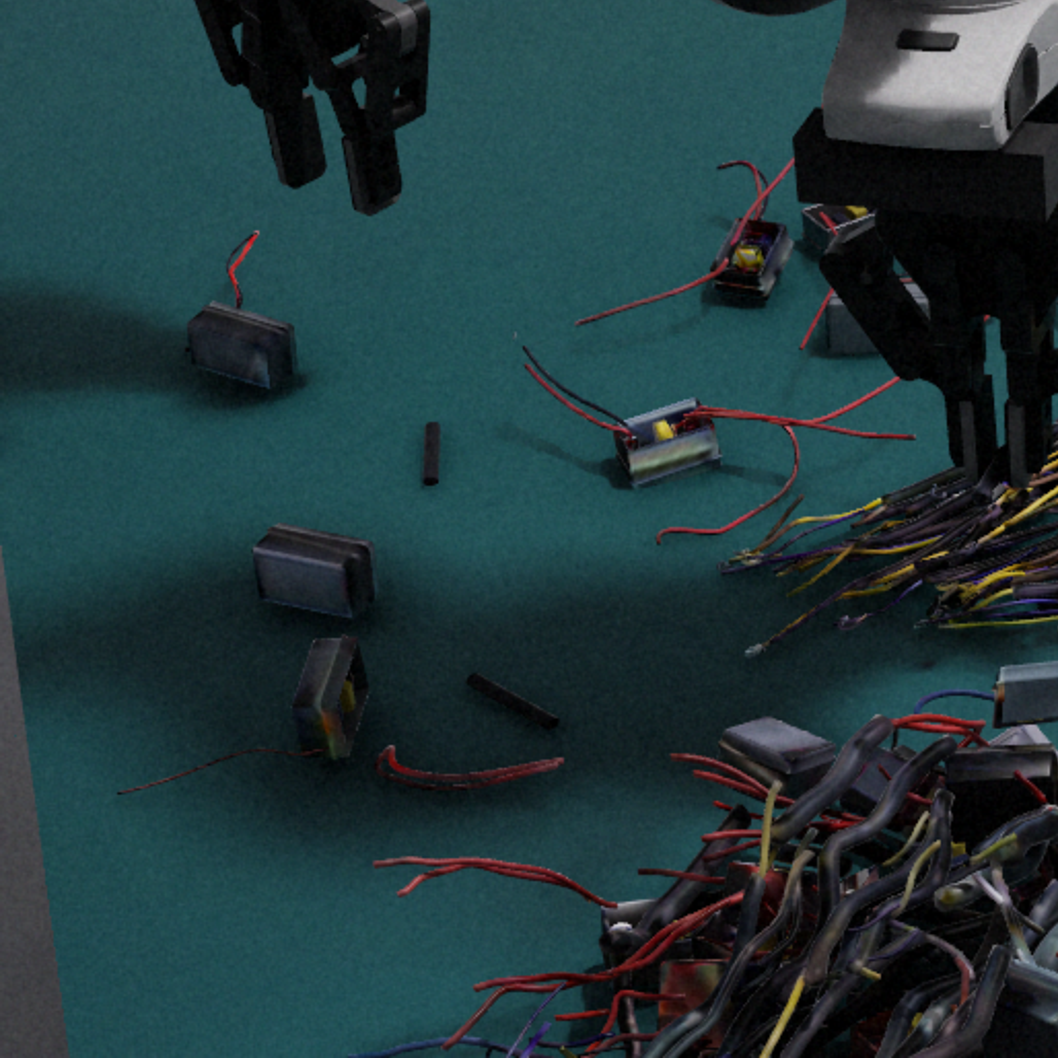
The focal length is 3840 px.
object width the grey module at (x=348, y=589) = 0.1 ft
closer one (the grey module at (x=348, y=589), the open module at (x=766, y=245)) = The grey module
